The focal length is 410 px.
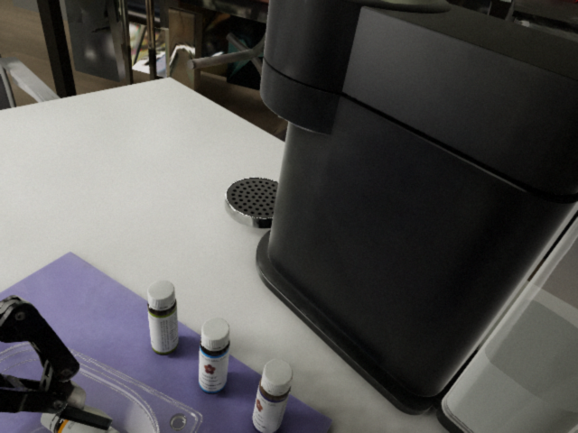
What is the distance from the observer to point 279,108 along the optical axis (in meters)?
0.337

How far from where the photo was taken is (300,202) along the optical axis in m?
0.382

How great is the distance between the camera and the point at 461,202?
0.265 metres

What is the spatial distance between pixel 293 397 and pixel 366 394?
6.8 centimetres

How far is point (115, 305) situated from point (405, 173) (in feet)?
1.001

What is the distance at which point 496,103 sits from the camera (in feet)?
0.755

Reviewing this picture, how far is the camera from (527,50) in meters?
0.235

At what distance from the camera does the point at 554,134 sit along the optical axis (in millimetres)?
215

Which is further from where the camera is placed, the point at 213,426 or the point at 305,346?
the point at 305,346

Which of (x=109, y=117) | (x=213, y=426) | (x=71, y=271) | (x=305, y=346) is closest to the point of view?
(x=213, y=426)

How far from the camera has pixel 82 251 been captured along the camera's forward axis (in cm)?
45.7

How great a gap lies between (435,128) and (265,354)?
0.255 m

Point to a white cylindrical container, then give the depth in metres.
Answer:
(264, 412), 0.305 metres

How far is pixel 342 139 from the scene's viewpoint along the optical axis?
319 mm

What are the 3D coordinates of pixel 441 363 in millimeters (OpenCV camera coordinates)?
(122, 119, 329)

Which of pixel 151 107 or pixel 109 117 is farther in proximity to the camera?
pixel 151 107

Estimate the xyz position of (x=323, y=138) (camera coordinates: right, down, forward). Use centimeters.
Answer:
(2.8, -6.4, 33.3)

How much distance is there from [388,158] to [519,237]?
0.099m
